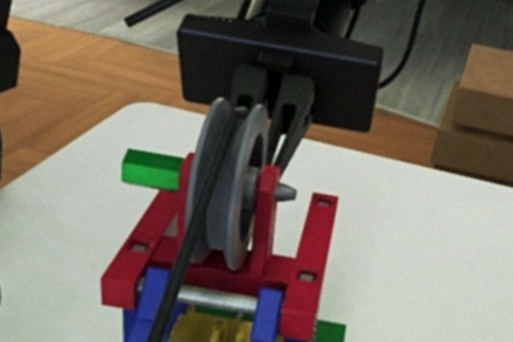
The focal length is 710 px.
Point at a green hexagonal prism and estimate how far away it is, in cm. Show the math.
Position in the image: (152, 168)
Opposite edges: (121, 165), (179, 175)
Size in pixels = sqrt((179 - 121)^2 + (175 - 165)^2) = 59 px
True size: about 2.4 cm
Depth = focal length * true size / size in pixels = 710 * 2.4 / 59 = 28.9 cm
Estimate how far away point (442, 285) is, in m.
0.625
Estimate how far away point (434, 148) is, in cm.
161.5
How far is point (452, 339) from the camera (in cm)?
56.3
